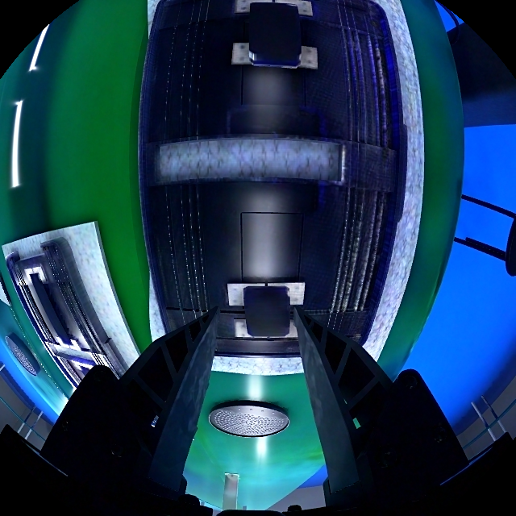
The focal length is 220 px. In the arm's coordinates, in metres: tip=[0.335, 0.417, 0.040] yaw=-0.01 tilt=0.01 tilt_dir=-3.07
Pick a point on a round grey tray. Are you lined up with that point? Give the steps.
Round grey tray: pixel (247, 423)
Spot straight below the gripper: (257, 290)
Gap right in the picture ≈ -0.014 m
Gap up in the picture ≈ -0.203 m
Picture right, in the arm's axes = (cos(yaw), sin(yaw)) = (cos(-0.01), sin(-0.01)) = (1.000, -0.010)
Picture up, in the arm's axes = (-sin(yaw), cos(yaw)) = (0.010, 1.000)
Move = gap right × picture right + gap up × picture up = -0.014 × (1.000, -0.010) + (-0.203) × (0.010, 1.000) = (-0.016, -0.203) m
Goal = tip + move = (0.335, 0.417) + (-0.016, -0.203) = (0.319, 0.214) m
Distance to move = √((-0.016)² + (-0.203)²) = 0.204 m
Lined up (within 0.02 m)? 0.204 ≥ 0.02, so no
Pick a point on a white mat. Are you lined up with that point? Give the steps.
White mat: pixel (88, 260)
Spot straight below the gripper: (257, 290)
Gap right in the picture ≈ -0.142 m
Gap up in the picture ≈ 0.014 m
Picture right, in the arm's axes = (cos(yaw), sin(yaw)) = (cos(-0.01), sin(-0.01)) = (1.000, -0.010)
Picture up, in the arm's axes = (-sin(yaw), cos(yaw)) = (0.010, 1.000)
Move = gap right × picture right + gap up × picture up = -0.142 × (1.000, -0.010) + 0.014 × (0.010, 1.000) = (-0.142, 0.015) m
Goal = tip + move = (0.335, 0.417) + (-0.142, 0.015) = (0.193, 0.432) m
Distance to move = √((-0.142)² + 0.015²) = 0.143 m
Lined up (within 0.02 m)? 0.143 ≥ 0.02, so no
